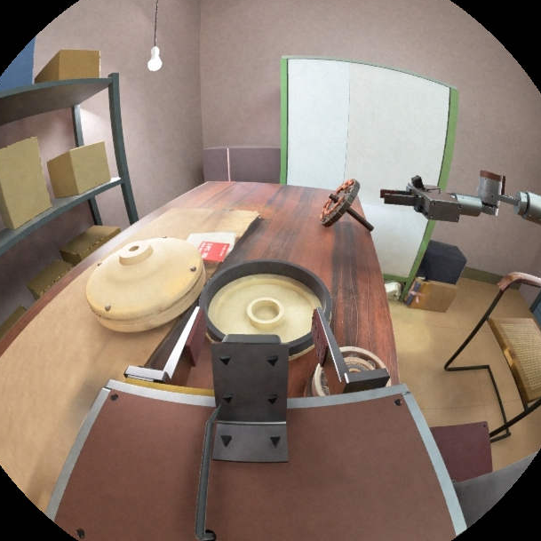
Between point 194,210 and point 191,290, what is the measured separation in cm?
39.1

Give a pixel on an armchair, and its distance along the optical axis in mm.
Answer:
[507,334], 533 mm

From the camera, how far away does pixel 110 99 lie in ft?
1.612

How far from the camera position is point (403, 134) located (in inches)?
34.18

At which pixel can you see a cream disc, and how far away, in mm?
[158,286], 240 mm

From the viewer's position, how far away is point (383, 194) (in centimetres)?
46.7

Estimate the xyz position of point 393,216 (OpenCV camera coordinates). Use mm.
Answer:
(706, -308, 1136)

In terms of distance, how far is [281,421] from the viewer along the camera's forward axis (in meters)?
0.074

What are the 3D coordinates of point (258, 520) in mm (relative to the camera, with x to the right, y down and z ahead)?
(-3, 78, 39)

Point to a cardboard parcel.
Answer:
(428, 298)

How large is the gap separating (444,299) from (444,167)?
90.2 centimetres

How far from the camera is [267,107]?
137.9 cm

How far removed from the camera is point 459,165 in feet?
3.895

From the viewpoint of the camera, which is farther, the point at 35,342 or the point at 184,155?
the point at 184,155

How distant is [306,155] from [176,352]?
1.173 m

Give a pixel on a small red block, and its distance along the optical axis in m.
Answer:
(211, 254), 0.366 m

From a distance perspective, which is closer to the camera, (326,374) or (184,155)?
(326,374)

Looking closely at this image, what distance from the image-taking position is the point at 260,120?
1.449 metres

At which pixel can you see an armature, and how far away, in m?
(336, 206), 0.448 m

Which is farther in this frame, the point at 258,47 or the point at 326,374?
the point at 258,47

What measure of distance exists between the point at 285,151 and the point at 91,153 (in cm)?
91.0

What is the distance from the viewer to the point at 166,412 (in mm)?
76
